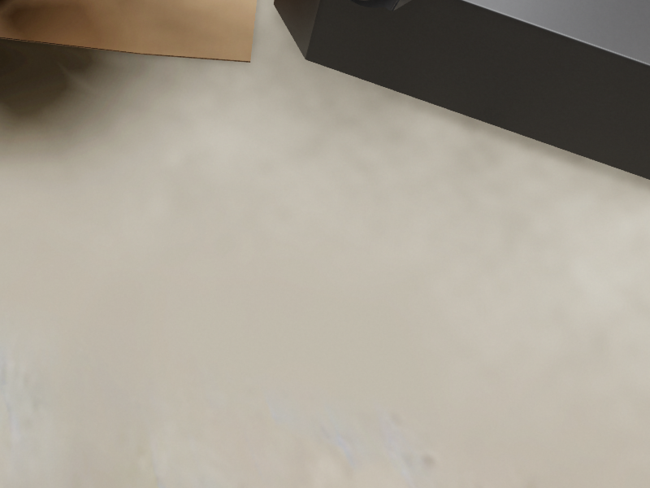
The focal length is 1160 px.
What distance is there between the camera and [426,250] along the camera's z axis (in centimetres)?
136.6

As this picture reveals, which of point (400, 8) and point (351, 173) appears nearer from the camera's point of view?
point (400, 8)

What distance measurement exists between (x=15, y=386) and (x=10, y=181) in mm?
240

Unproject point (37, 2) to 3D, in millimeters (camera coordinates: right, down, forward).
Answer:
(-352, -295, 1414)

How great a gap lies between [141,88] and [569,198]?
1.765 ft

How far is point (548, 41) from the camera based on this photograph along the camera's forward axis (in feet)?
4.05

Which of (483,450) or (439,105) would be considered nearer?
(483,450)

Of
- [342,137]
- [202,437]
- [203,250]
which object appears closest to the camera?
[202,437]

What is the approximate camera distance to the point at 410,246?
1.36 meters

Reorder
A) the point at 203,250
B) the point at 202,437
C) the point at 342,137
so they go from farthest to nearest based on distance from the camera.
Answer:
the point at 342,137, the point at 203,250, the point at 202,437

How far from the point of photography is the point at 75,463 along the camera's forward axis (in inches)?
47.65

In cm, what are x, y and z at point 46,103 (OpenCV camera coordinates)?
(-32.8, -16.5, 136.6)

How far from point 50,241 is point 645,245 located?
0.71 metres

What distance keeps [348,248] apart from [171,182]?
0.721 feet

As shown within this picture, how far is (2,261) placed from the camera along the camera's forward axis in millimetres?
1283

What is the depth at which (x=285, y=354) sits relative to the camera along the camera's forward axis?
50.78 inches

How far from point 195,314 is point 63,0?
0.44 metres

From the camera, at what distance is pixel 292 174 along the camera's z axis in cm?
137.8

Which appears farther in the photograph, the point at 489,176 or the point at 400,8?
the point at 489,176

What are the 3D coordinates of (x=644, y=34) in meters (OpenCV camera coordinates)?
(0.343, -0.224, 1.234)

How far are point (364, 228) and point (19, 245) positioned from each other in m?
0.39

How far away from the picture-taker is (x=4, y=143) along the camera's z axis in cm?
133.8

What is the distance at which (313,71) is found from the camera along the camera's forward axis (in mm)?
1439
